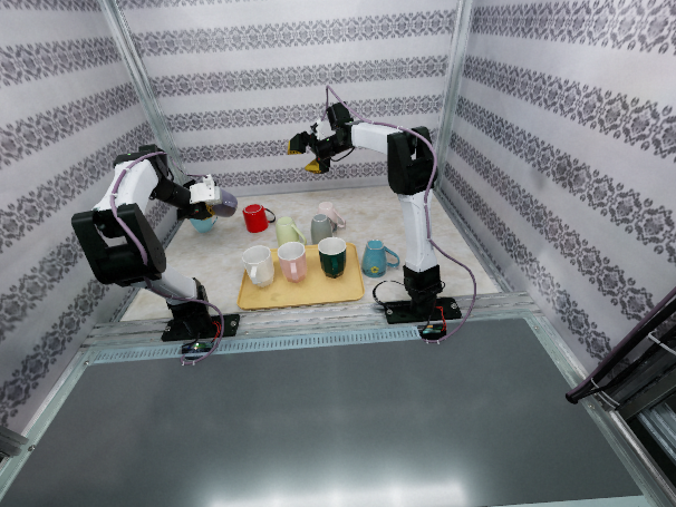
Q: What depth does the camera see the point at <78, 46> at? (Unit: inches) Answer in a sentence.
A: The scene depth at the point at <78, 46> is 31.9 in.
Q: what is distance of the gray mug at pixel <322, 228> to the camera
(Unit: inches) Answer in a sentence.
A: The camera is separated from the gray mug at pixel <322, 228> by 39.3 in.
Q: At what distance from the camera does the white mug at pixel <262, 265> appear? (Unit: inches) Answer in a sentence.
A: In this image, the depth of the white mug at pixel <262, 265> is roughly 32.6 in.
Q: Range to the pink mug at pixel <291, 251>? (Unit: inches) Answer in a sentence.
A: The distance between the lens and the pink mug at pixel <291, 251> is 35.4 in.
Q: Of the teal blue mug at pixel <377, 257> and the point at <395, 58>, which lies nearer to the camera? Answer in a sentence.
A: Measured from the camera, the closer of the teal blue mug at pixel <377, 257> and the point at <395, 58> is the teal blue mug at pixel <377, 257>.
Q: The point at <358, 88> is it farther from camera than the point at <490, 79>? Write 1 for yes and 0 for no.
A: 1
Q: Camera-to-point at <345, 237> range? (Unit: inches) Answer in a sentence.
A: In this image, the depth of the point at <345, 237> is roughly 42.5 in.
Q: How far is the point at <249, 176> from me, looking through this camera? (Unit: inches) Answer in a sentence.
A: The distance between the camera and the point at <249, 176> comes out to 53.0 in.
